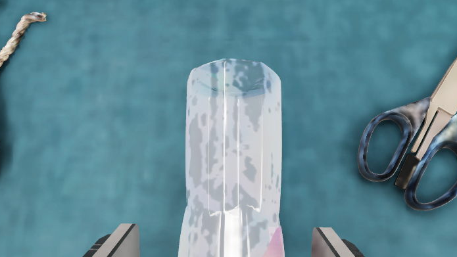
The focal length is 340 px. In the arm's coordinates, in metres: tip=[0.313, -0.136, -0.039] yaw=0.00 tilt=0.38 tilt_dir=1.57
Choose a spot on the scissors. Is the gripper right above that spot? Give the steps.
Scissors: at (445, 94)
Spot straight below the gripper: (225, 239)
Gap right in the image: about 0.135 m
Gap up in the image: about 0.091 m
Image right, in the arm's axes = (cos(yaw), sin(yaw)) = (cos(0.00), sin(0.00)) = (1.000, 0.000)
Image up, in the arm's axes = (-sin(yaw), cos(yaw)) = (0.000, 1.000)
Move = gap right * image right + gap up * image up = 0.135 * (1.000, 0.000) + 0.091 * (0.000, 1.000) = (0.135, 0.091) m
Target = tip + move = (0.313, -0.136) + (0.135, 0.091) = (0.448, -0.045) m
Length of the move = sqrt(0.135^2 + 0.091^2) = 0.163 m
Lined up (within 0.02 m)? 0.163 >= 0.02, so no
